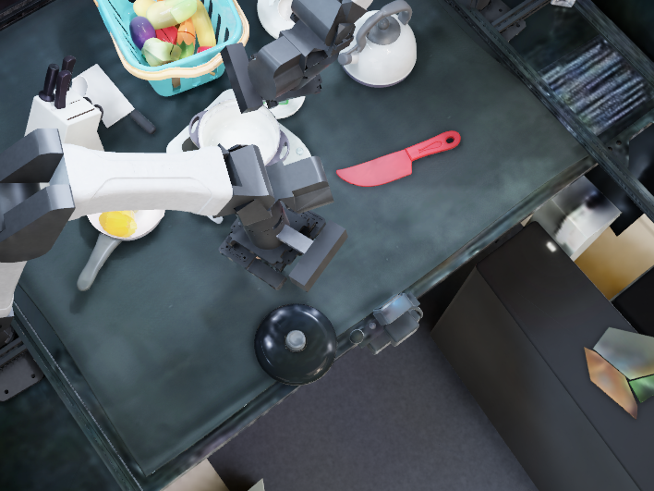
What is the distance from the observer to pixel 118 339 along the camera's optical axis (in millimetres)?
1181

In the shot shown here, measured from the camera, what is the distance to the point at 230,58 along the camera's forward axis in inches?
44.61

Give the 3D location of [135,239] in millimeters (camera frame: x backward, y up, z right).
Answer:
(-1210, 9, -276)

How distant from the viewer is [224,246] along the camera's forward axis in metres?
1.130

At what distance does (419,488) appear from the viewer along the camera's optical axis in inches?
73.46

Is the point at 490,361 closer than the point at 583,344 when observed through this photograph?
No

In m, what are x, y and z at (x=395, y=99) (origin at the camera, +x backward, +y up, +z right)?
(-1.341, 0.232, 0.109)

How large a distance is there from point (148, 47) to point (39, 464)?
613mm

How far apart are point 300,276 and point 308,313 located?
16.1 centimetres

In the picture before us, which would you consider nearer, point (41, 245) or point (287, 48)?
point (41, 245)

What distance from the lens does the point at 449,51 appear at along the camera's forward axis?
1.378 meters

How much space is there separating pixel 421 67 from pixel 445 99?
0.067 metres

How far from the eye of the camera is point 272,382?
117.0cm

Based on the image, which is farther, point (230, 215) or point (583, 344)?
point (583, 344)

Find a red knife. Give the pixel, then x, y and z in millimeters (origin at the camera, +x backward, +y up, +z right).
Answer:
(387, 174), at (-1290, 109, 93)

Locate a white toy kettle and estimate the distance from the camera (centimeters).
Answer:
(400, 62), 131.0 centimeters

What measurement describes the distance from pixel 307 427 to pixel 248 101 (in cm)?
97.8

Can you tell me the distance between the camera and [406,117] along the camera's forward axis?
4.364ft

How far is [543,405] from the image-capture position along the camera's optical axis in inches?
62.39
